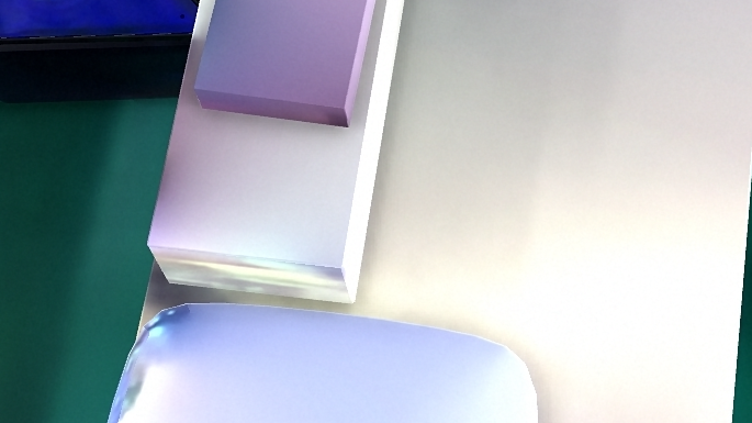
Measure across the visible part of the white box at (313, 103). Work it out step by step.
Actual size ≈ 9.8 cm
Edges: (182, 81), (385, 115)
Size in the image = √((385 − 182)² + (115 − 81)²) = 206 px
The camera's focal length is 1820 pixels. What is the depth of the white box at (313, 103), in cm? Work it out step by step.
Depth = focal length × actual size ÷ size in the image = 1820 × 9.8 ÷ 206 = 86.6 cm
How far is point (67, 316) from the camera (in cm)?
135.7
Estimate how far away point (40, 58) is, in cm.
135.1
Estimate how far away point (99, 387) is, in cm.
133.3
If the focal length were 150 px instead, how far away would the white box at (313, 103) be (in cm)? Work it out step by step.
Depth = focal length × actual size ÷ size in the image = 150 × 9.8 ÷ 206 = 7.1 cm
